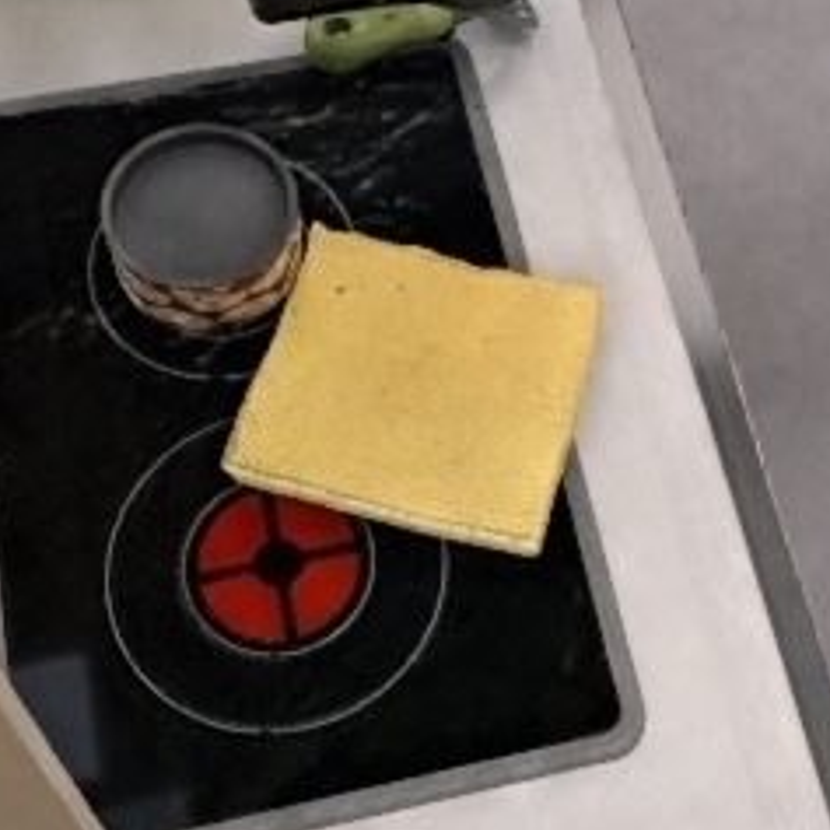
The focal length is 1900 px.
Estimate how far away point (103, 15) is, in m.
0.710
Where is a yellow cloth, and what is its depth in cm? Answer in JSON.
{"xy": [474, 397], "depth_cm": 63.0}
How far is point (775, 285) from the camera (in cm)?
146.9
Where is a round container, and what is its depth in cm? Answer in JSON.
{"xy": [222, 225], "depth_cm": 63.6}
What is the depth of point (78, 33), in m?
0.705
